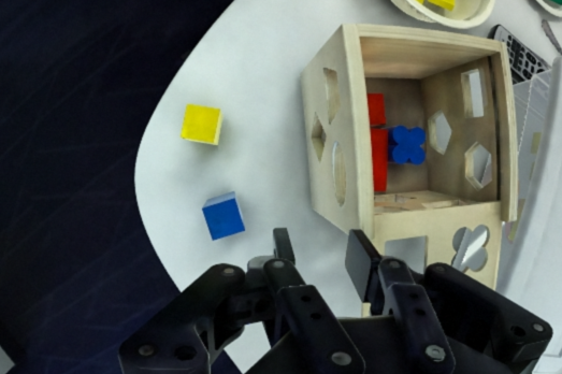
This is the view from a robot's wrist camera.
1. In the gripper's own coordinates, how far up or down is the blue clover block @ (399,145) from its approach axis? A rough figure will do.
In gripper coordinates, the vertical delta from the gripper's pointing axis to the blue clover block @ (399,145) is 4cm up.
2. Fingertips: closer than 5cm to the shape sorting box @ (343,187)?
nope
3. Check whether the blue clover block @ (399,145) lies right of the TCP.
yep
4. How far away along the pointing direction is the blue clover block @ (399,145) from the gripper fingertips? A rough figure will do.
Counting only the direction the gripper points, the blue clover block @ (399,145) is ahead of the jaw tips by 13cm.
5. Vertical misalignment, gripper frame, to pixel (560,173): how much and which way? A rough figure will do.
The gripper's vertical error to pixel (560,173), expressed in its own frame, is 3cm up.
